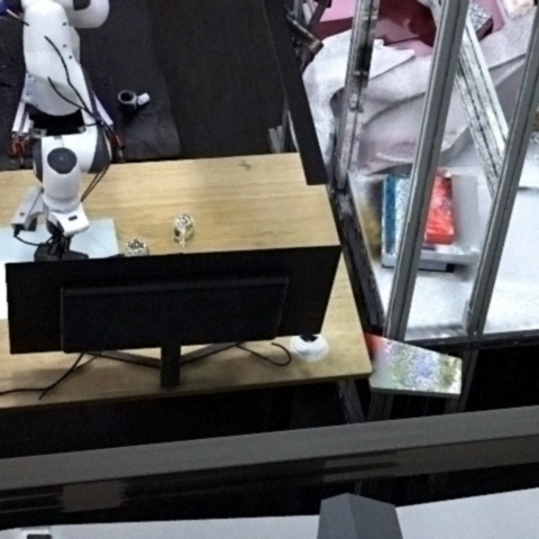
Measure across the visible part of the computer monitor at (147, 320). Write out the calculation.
Physical span ~ 72.8 cm
Edges: (9, 329), (326, 310)
Span in pixels = sqrt((326 - 9)**2 + (329 - 310)**2) = 318 px
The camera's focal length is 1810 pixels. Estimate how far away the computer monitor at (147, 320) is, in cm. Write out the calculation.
Depth = focal length * physical span / span in pixels = 1810 * 72.8 / 318 = 414.4 cm
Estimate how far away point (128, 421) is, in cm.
513.5
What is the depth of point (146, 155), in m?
4.860
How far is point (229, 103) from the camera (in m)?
6.048
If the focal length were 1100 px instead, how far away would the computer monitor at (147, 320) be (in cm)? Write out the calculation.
Depth = focal length * physical span / span in pixels = 1100 * 72.8 / 318 = 251.8 cm
